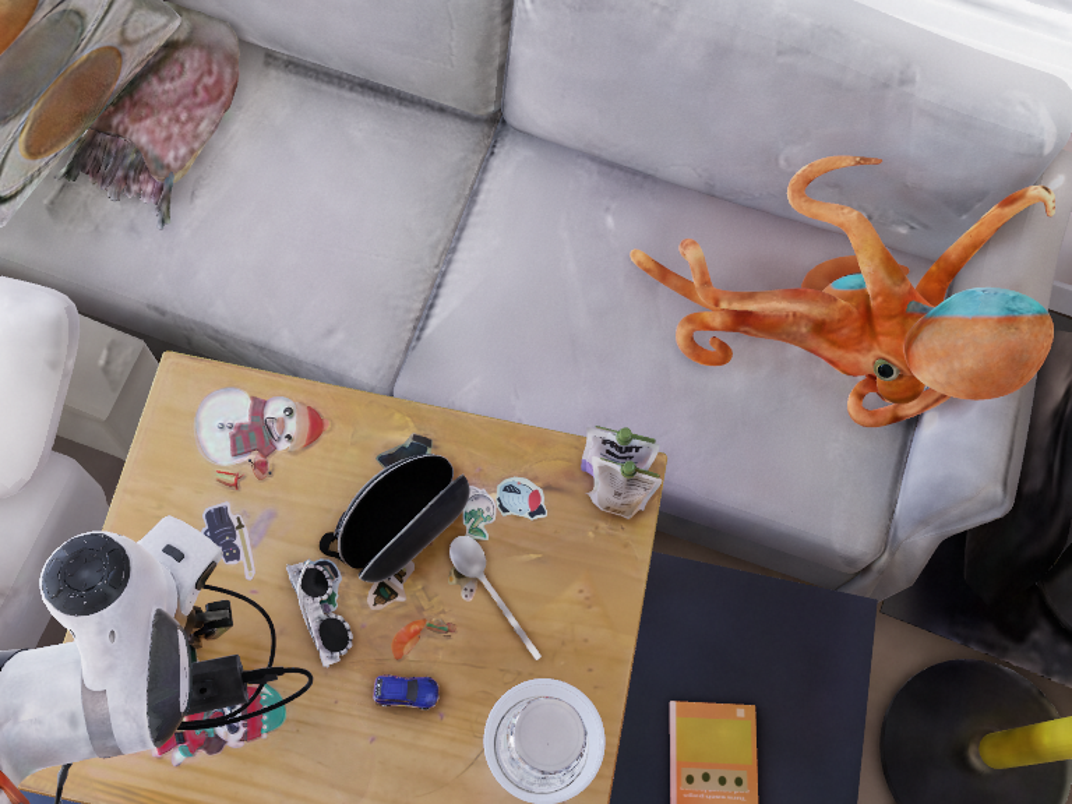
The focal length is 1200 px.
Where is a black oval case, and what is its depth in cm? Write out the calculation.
Position in the image: (397, 494)
Opposite edges: (347, 565), (449, 462)
Span in the image = sqrt((449 - 347)^2 + (565 - 462)^2) = 145 px
Physical span: about 16.2 cm
Distance = focal length * physical span / span in the image = 1200 * 16.2 / 145 = 134.1 cm
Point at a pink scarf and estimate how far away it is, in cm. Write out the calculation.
Position in the image: (196, 59)
Opposite edges: (111, 199), (207, 15)
Span in the image = sqrt((207 - 111)^2 + (199 - 15)^2) = 208 px
Physical span: about 38.2 cm
Distance = focal length * physical span / span in the image = 1200 * 38.2 / 208 = 220.4 cm
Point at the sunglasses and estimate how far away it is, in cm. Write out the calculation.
Position in the image: (330, 627)
Opposite edges: (304, 565), (339, 656)
Span in the image = sqrt((339 - 304)^2 + (656 - 565)^2) = 97 px
Physical span: about 10.5 cm
Distance = focal length * physical span / span in the image = 1200 * 10.5 / 97 = 129.9 cm
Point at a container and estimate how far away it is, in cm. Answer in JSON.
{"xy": [538, 746], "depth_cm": 108.1}
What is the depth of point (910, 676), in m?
2.27
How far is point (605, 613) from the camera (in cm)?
133.9
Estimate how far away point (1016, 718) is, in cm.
220.2
